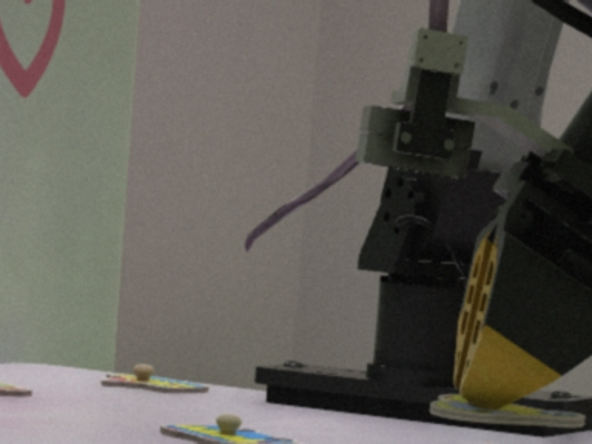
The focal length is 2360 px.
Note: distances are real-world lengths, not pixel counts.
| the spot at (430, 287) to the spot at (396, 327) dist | 3 cm |
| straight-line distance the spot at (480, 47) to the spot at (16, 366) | 41 cm |
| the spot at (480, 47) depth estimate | 134 cm |
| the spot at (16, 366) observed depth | 155 cm |
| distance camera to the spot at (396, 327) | 139 cm |
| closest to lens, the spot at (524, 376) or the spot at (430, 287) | The spot at (524, 376) |
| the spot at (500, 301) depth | 90 cm |
